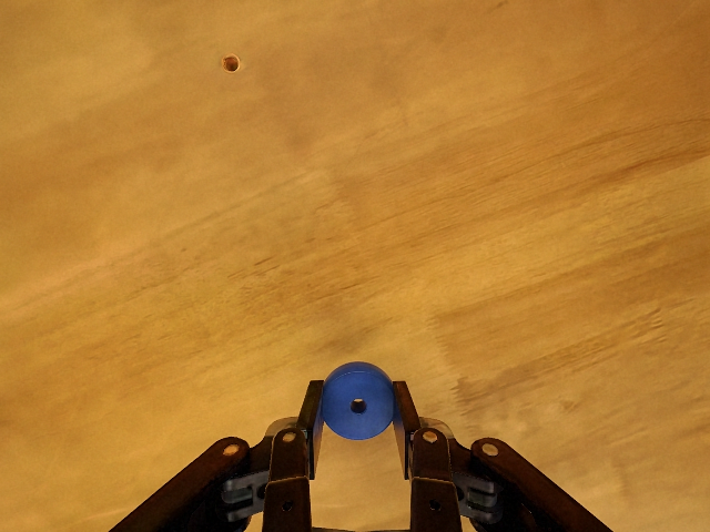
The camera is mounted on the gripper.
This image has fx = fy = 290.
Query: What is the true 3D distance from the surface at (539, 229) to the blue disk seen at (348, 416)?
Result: 15.1 centimetres
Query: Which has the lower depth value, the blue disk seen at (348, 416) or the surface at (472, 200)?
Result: the blue disk seen at (348, 416)
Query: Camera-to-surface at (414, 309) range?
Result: 17.9 centimetres
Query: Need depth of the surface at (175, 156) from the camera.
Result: 16.8 centimetres
